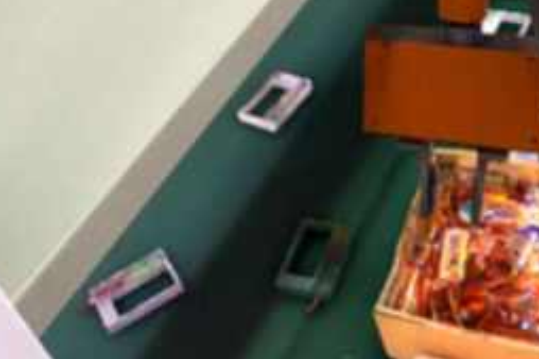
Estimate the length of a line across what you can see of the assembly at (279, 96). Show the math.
True span ~ 8.9 cm
Edge pixels: (253, 125), (298, 76)
Span in pixels = sqrt((298 - 253)**2 + (125 - 76)**2) = 67 px
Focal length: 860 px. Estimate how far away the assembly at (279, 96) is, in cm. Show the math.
Depth = focal length * true span / span in pixels = 860 * 8.9 / 67 = 114.2 cm
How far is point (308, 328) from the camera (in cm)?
84.6
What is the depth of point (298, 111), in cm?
109.0
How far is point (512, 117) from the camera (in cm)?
72.2
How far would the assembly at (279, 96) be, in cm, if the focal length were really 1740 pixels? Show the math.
Depth = focal length * true span / span in pixels = 1740 * 8.9 / 67 = 231.1 cm
